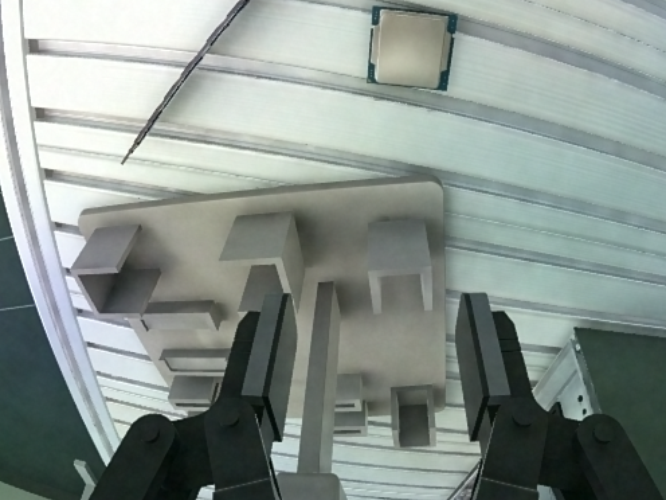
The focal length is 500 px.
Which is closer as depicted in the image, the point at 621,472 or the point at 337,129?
the point at 621,472

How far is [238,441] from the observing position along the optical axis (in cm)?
10.2

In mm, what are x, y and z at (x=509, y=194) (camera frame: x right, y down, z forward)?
(98, -31, 267)

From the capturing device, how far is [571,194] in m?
0.250

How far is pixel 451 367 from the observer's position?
348 millimetres

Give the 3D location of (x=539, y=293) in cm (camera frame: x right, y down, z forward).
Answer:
(13.0, 2.8, 29.7)

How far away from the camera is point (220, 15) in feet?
0.678

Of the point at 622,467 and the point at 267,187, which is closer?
the point at 622,467

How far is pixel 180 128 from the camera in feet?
0.849

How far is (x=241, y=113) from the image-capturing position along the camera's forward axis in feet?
0.780

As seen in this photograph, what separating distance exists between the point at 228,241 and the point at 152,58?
103 millimetres

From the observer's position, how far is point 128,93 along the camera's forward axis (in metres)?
0.234

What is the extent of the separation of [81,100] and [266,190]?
4.46 inches

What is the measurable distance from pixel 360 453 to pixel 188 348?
7.77 inches

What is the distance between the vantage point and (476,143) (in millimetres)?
237

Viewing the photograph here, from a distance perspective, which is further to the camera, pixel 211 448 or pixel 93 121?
pixel 93 121

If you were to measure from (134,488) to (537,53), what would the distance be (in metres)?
0.237
